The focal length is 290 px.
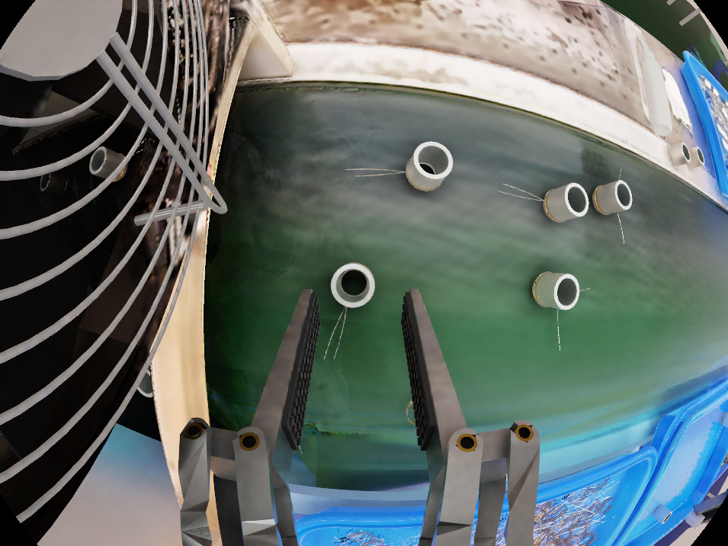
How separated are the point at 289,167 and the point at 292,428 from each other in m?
0.17

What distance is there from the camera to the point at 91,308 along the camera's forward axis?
0.08 metres

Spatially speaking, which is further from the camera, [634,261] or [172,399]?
[634,261]

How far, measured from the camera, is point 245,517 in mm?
49

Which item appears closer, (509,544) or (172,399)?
(509,544)

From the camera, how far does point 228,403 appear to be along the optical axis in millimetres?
196

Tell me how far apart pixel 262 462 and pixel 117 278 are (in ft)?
0.30

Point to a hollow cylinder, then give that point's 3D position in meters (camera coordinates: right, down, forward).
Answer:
(436,157), at (0.047, -0.075, 0.177)

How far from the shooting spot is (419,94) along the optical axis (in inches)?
7.63

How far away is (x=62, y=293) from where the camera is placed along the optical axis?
0.191ft

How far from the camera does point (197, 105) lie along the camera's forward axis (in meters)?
0.10

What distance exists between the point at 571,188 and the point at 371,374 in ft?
0.65

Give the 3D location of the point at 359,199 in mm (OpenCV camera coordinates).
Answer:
(-3, -50, 195)

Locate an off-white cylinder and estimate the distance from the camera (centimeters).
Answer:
[368, 292], 16.4 centimeters

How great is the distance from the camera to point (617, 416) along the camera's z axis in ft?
0.66

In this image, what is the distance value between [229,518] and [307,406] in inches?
5.23

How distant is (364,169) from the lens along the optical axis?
194 mm

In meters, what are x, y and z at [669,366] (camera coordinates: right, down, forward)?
(0.370, 0.114, 0.203)

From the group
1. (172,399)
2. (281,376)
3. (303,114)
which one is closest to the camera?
(281,376)
